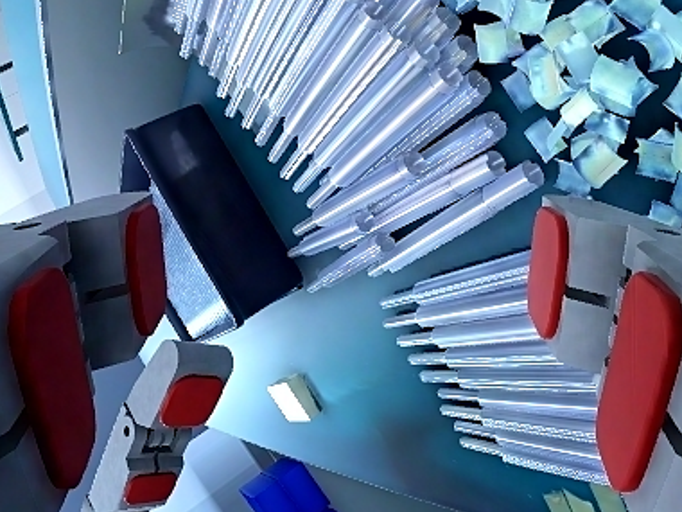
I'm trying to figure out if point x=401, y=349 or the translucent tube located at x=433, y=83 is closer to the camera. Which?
The translucent tube located at x=433, y=83.

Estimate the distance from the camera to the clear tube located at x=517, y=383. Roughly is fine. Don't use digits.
Twenty-two centimetres.

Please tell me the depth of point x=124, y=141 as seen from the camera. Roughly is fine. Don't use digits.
Thirty-six centimetres.

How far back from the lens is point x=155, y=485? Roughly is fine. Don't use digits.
Twenty-four centimetres.

